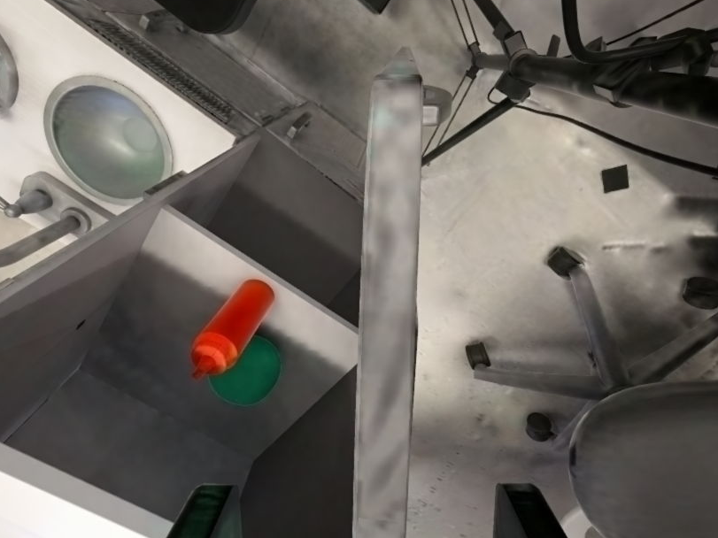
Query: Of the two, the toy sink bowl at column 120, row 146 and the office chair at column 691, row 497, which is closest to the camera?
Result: The toy sink bowl.
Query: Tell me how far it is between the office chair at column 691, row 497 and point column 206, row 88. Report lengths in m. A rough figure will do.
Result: 0.99 meters.
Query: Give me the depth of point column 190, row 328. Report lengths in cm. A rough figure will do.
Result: 41 centimeters.
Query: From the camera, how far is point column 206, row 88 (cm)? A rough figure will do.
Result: 52 centimeters.
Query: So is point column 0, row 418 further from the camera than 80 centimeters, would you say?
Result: Nope.
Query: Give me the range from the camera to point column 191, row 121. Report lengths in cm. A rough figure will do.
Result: 46 centimeters.
